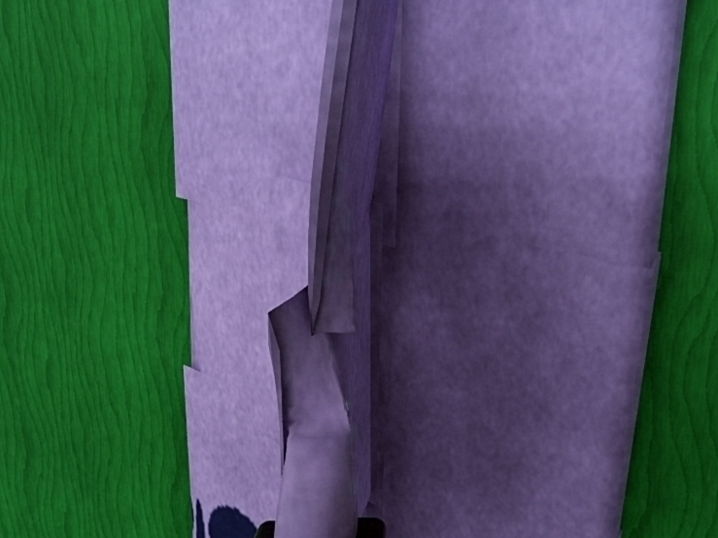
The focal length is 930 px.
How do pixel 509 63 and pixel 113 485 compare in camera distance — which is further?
pixel 113 485

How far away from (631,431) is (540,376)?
2.5 centimetres

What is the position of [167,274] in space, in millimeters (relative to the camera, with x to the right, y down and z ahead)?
(-61, 2, 299)

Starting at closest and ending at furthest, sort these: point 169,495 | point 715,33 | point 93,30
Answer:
point 715,33, point 93,30, point 169,495

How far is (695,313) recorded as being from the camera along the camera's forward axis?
21.0 cm

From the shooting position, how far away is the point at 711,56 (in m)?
0.192

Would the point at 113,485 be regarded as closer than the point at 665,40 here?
No

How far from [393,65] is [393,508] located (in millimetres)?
128

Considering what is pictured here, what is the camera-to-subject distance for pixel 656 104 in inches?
7.75

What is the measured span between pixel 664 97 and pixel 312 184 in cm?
8.7

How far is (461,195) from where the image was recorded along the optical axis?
22.9cm

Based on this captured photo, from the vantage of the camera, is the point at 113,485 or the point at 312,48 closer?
the point at 312,48

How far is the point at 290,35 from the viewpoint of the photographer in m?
0.232

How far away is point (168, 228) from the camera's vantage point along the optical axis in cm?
29.4

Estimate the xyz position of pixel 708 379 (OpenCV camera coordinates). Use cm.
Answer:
(8.1, 2.6, 21.2)

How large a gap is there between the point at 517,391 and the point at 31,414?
0.209m

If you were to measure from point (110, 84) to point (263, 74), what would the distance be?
0.236 ft

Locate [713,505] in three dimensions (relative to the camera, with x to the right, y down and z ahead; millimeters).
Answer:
(85, 57, 220)

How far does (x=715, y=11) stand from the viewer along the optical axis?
18.9 centimetres

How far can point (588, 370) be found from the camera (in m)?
0.223

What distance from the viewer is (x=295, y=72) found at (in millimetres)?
234

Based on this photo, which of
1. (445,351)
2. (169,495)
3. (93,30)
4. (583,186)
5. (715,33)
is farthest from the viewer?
(169,495)
